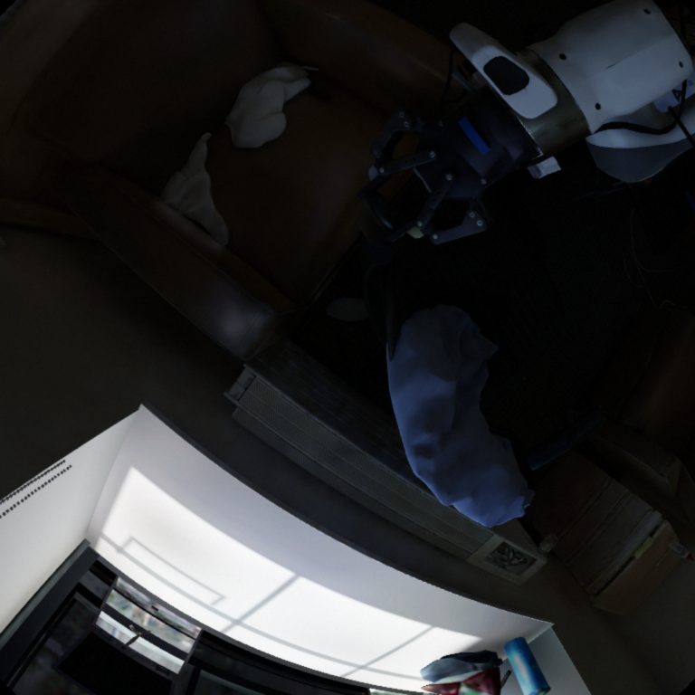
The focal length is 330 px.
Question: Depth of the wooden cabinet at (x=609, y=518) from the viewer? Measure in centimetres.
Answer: 87.4 cm.

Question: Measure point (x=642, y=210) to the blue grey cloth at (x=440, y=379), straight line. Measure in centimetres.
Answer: 66.5 cm.

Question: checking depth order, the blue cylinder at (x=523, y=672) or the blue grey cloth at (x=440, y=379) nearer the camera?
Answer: The blue grey cloth.

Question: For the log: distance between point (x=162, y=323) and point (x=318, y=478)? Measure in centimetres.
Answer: 58.9 cm.

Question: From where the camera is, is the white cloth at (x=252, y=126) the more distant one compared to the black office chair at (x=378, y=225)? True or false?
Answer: True.

